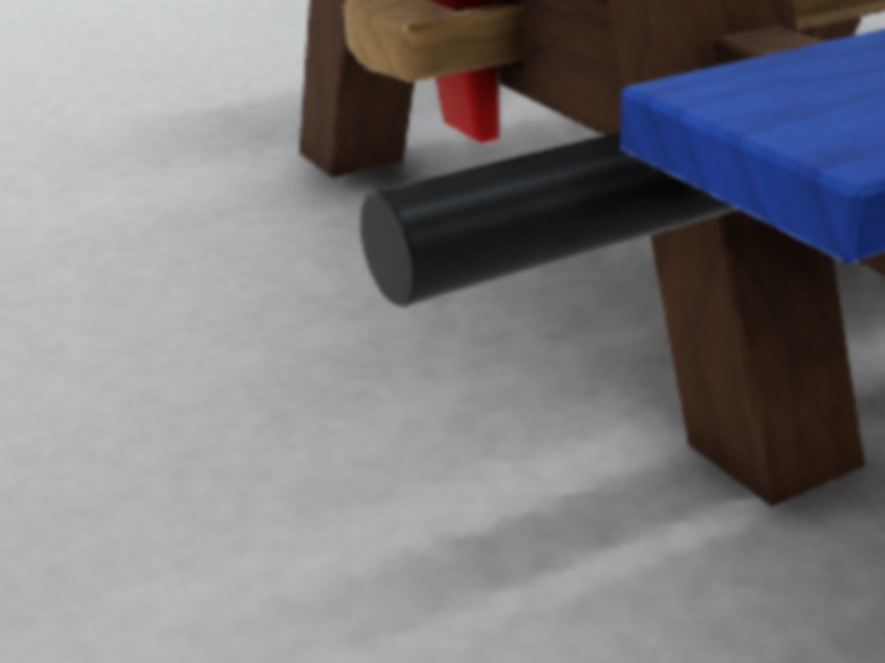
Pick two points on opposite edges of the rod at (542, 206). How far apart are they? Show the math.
Actual size ≈ 1.1 cm
Edges: (528, 155), (559, 261)
Size in the image = √((559 − 528)² + (261 − 155)²) = 110 px
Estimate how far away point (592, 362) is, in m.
0.18
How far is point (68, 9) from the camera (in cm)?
36.1
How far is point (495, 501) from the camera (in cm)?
15.3
